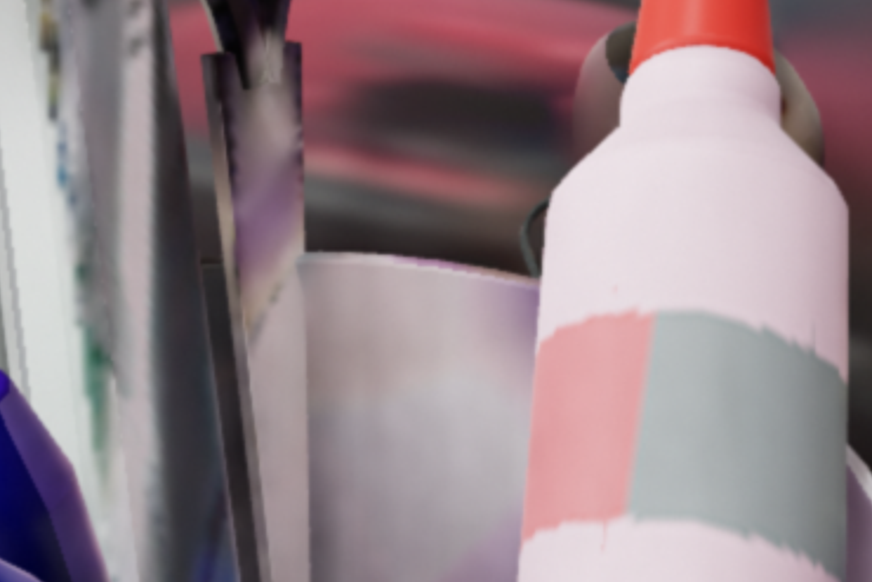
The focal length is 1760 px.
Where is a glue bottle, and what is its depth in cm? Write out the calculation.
Pixel: (670, 295)
Opposite edges: (532, 383), (847, 386)
Size in pixels = √((847 − 532)² + (386 − 383)²) = 315 px
True size ≈ 3.2 cm
Depth = focal length × true size ÷ size in pixels = 1760 × 3.2 ÷ 315 = 17.9 cm
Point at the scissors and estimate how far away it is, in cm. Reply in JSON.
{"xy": [265, 90], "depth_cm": 22.1}
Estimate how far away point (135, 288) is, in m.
0.20
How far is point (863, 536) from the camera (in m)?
0.19
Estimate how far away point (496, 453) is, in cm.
23.9
